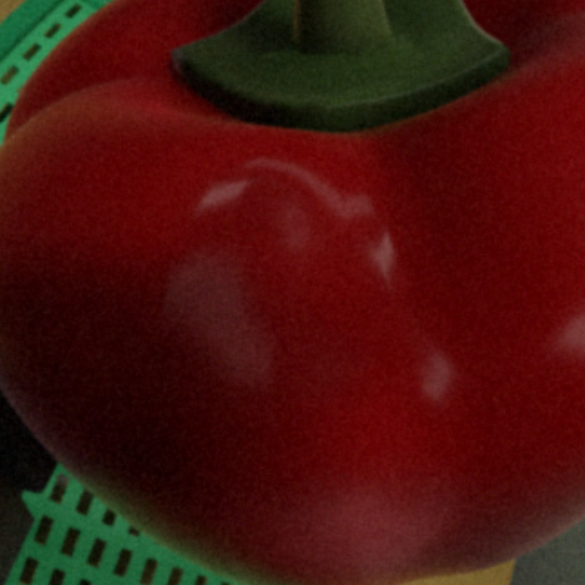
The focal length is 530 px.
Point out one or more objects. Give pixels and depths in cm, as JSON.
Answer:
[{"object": "red pepper", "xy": [450, 210], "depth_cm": 2.2}]

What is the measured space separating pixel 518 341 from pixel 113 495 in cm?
2.1

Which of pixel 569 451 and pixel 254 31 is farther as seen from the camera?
pixel 254 31

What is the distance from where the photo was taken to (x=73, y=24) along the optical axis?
0.498 ft

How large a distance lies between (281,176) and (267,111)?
11 millimetres

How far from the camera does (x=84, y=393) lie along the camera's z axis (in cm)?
2.2

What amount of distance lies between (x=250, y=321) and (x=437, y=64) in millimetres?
26

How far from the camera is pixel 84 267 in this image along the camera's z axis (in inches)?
0.87

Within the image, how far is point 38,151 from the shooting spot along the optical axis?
0.093 ft

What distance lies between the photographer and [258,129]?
2.6 cm

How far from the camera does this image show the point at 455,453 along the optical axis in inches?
0.86

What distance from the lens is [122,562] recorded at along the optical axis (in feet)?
0.679

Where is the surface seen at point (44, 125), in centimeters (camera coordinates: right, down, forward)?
(-1.6, -1.0, 3.1)

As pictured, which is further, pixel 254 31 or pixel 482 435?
pixel 254 31

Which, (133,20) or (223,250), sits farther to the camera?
(133,20)

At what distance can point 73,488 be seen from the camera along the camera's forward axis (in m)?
0.119

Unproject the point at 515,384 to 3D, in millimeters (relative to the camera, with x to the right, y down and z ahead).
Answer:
(9, 4, 20)
